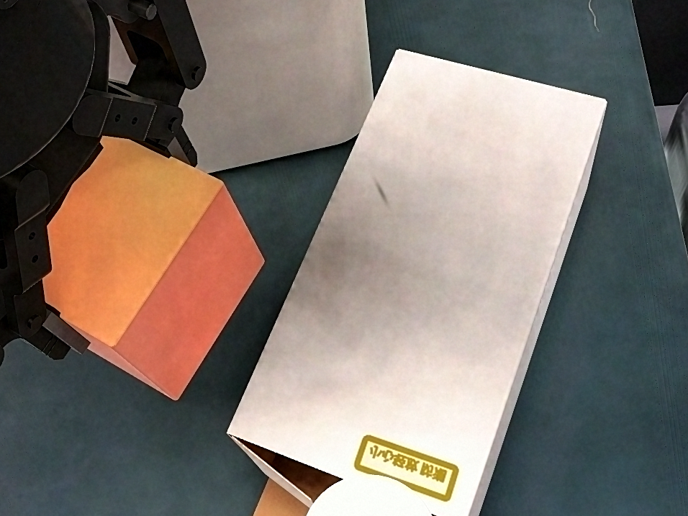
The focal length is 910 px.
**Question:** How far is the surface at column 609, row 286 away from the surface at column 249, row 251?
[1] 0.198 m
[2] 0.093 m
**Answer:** [1]

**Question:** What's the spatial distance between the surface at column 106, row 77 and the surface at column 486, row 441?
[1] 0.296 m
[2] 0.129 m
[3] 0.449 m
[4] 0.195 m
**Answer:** [4]

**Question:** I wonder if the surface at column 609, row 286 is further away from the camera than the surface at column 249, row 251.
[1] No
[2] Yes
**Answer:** [2]

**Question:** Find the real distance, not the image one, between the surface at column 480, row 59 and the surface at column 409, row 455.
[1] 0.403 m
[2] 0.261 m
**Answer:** [2]

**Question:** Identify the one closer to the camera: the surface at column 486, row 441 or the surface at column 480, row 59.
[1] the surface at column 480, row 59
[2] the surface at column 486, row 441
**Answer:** [2]

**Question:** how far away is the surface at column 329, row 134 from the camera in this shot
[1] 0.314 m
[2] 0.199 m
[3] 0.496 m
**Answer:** [3]

